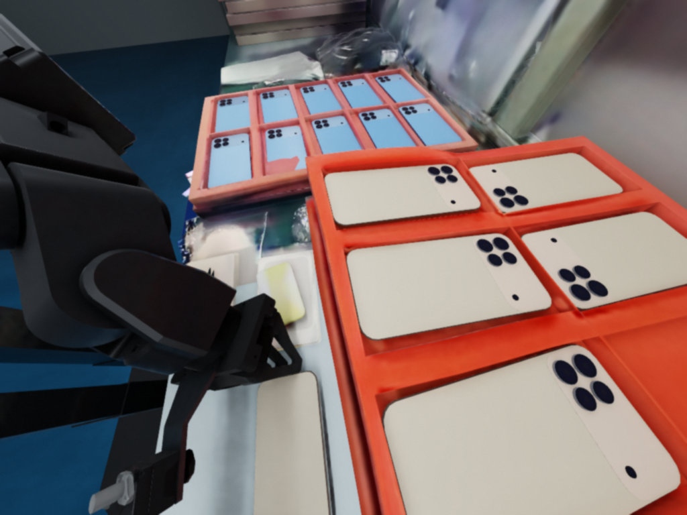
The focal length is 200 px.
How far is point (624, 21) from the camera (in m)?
0.268
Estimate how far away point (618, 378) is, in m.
0.144
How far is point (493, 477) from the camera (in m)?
0.111
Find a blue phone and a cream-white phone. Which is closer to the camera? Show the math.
Blue phone: at (229, 112), depth ≈ 48.9 cm
Cream-white phone: at (507, 190), depth ≈ 22.9 cm
Comparison: 22.9 < 48.9
Closer to the camera: cream-white phone
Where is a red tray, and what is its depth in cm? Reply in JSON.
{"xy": [275, 183], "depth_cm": 35.5}
